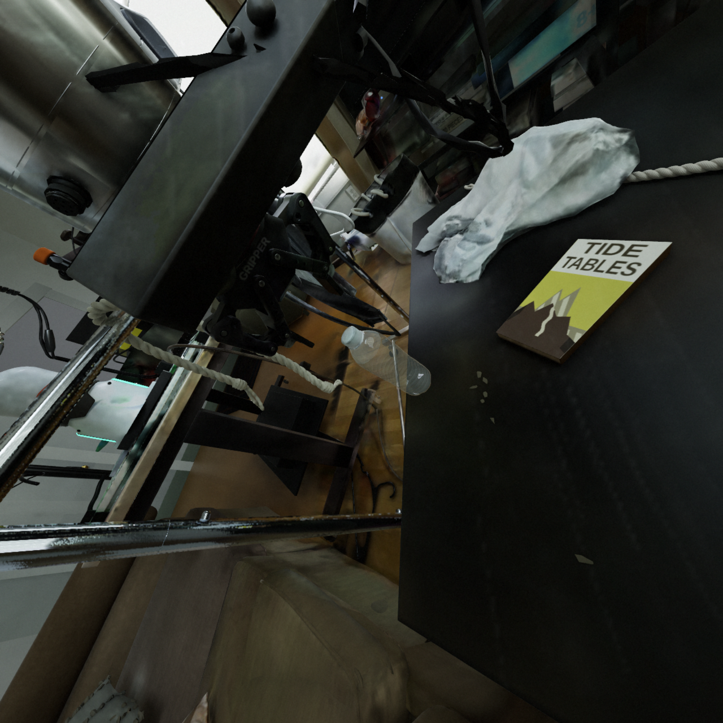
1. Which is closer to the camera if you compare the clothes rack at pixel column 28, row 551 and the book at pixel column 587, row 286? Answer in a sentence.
The clothes rack is closer to the camera.
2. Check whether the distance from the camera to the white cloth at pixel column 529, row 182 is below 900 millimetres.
Yes
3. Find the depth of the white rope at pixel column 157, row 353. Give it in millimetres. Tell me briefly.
281 millimetres.
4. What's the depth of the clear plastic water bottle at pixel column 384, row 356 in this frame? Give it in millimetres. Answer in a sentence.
I'd estimate 322 millimetres.
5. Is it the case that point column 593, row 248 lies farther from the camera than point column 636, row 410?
Yes
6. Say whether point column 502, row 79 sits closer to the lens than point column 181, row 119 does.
No
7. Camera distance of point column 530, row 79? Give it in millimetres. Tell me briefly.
Roughly 872 millimetres from the viewpoint.
